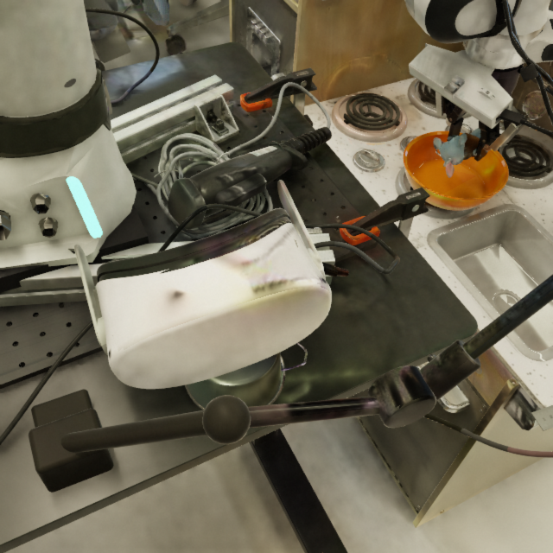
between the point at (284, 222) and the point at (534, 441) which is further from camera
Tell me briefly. Probably the point at (534, 441).
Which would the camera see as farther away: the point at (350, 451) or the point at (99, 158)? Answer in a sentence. It would be the point at (350, 451).
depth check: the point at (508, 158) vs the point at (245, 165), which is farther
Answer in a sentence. I'd go with the point at (508, 158).
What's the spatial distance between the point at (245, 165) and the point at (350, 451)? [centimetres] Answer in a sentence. The distance is about 82 cm.
